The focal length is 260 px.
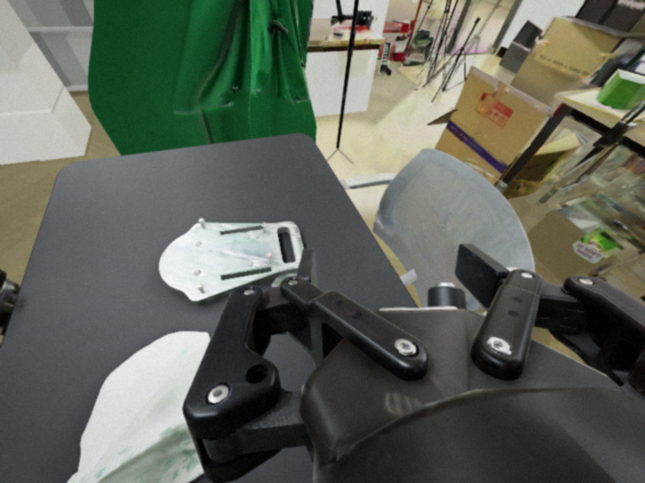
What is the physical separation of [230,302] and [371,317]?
0.056m

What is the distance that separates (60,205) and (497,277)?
83.9 cm

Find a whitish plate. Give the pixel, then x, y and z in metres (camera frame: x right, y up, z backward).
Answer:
[204, 257], at (-0.236, -0.033, -0.510)

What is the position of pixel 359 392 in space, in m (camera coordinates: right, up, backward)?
(0.010, -0.039, -0.066)

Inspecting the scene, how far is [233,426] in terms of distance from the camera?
63mm

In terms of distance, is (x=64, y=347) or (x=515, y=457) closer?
(x=515, y=457)

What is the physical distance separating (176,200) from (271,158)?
0.287 m

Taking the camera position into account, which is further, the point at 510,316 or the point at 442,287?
the point at 442,287

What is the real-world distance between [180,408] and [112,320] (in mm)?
221

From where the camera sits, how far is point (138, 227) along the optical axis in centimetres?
56.8

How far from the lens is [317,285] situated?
516 mm

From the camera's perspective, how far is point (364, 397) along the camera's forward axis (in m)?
0.064

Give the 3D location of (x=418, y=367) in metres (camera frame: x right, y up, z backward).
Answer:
(0.025, -0.033, -0.066)

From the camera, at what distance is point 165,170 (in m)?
0.689

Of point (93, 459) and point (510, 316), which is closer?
point (510, 316)

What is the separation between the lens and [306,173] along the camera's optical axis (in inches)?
28.73

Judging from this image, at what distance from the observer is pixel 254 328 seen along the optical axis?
10.8cm

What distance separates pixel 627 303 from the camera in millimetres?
89
